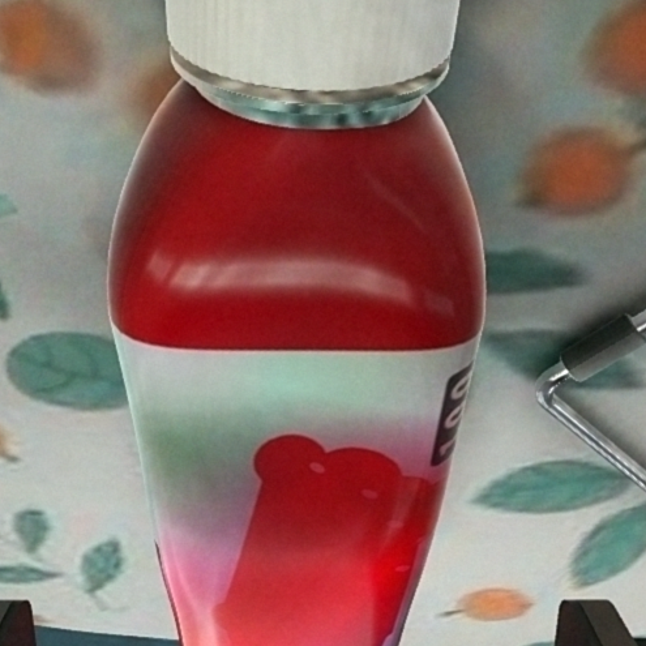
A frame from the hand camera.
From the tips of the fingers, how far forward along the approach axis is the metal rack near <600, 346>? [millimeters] 60 millimeters
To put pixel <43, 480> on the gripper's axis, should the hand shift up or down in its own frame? down
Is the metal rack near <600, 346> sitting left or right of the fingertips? right
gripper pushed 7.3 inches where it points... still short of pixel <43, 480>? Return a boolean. false
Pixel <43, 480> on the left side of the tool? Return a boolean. true
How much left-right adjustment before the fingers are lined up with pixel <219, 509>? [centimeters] 1.3 centimeters to the left
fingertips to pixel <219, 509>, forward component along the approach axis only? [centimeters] 0.6 centimeters
